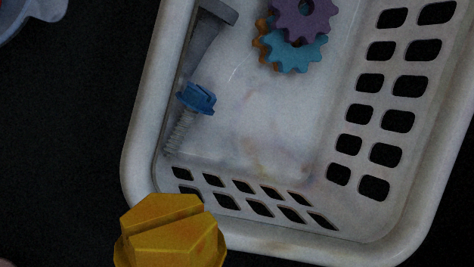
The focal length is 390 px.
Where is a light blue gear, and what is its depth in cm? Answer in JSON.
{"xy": [276, 48], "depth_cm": 29.6}
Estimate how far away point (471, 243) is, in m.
0.340
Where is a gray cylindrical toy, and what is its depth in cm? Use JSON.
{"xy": [219, 15], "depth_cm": 27.0}
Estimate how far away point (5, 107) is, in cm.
29.0
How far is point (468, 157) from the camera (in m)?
0.365
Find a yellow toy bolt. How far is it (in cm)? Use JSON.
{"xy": [153, 243], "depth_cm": 10.2}
